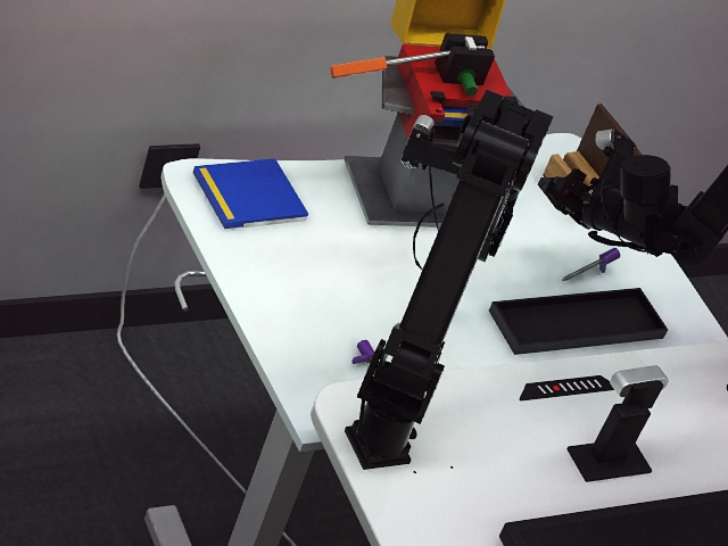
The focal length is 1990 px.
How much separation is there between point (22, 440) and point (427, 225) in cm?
83.7

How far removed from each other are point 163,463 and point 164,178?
2.288 ft

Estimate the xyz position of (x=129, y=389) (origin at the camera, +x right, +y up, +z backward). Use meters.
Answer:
(-0.398, -0.197, -3.364)

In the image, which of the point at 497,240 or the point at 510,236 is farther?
the point at 510,236

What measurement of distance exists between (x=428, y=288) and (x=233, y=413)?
1187 millimetres

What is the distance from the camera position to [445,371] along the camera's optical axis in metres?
2.479

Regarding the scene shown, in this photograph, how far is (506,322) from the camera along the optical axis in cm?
267.3

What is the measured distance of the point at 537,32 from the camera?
10.997ft

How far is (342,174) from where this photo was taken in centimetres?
283.9

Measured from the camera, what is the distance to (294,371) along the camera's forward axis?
8.263 feet

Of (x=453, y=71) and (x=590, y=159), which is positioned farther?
(x=590, y=159)

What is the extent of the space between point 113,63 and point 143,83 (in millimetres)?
73

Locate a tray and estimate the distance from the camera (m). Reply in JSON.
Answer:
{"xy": [575, 324], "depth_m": 2.731}

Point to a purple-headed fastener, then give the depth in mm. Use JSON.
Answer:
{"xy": [611, 255], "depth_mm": 2815}

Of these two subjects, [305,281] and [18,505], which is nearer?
[305,281]

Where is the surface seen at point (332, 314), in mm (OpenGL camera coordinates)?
(-41, -55, -2617)

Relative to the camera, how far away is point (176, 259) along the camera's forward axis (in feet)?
11.203

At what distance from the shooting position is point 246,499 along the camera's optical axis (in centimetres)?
279.9

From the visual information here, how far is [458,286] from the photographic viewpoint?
225.8 cm

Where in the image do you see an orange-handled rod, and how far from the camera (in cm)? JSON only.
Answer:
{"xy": [336, 69], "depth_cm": 264.6}

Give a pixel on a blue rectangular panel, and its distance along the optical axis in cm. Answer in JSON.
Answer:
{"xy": [248, 188], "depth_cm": 273.6}
